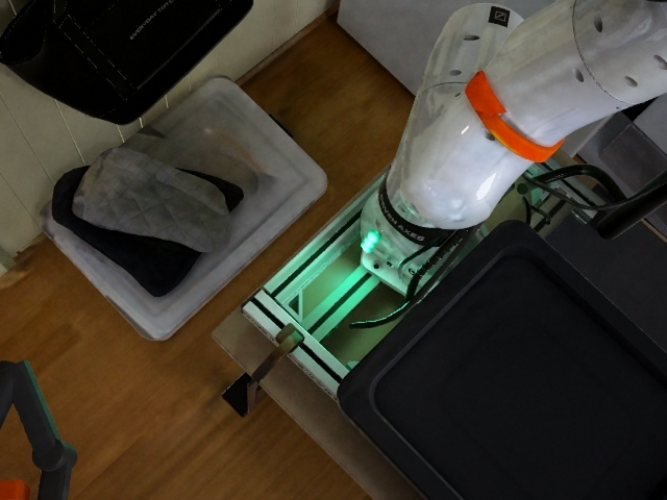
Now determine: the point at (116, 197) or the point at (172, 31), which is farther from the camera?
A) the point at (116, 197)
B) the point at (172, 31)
A) the point at (116, 197)
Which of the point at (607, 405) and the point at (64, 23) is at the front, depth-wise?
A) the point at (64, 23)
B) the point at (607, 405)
B) the point at (607, 405)
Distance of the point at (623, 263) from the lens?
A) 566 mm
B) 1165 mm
B) 1165 mm
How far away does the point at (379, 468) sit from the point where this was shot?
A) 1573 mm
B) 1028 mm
B) 1028 mm
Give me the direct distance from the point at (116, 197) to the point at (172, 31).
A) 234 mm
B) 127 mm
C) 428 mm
C) 428 mm
